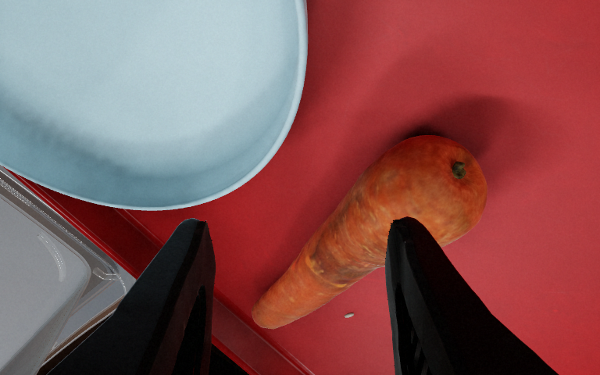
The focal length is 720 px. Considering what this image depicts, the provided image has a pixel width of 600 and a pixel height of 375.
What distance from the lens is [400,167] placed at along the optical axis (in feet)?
0.713

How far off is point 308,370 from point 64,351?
18.1 cm

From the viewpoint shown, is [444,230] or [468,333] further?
[444,230]

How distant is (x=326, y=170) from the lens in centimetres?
26.6

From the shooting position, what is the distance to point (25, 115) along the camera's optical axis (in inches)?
11.65

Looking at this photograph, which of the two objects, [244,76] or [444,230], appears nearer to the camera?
[444,230]

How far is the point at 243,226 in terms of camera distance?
1.001 ft

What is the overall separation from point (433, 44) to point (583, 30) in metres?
0.042

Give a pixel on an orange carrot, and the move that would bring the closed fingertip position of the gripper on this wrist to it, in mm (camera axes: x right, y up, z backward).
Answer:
(455, 198), offset (46, 8, -70)

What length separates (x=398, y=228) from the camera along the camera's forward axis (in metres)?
0.133

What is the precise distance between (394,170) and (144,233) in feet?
0.501

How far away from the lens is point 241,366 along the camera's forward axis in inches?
13.97

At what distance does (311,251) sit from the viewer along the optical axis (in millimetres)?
269

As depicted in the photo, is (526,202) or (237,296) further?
(237,296)

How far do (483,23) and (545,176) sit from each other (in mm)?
59

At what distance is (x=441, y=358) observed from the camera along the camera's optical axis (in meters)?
0.101

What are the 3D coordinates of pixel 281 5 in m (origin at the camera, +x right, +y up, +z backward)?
(-0.006, 0.056, -0.219)

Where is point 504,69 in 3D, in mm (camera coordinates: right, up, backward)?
(61, 35, -213)
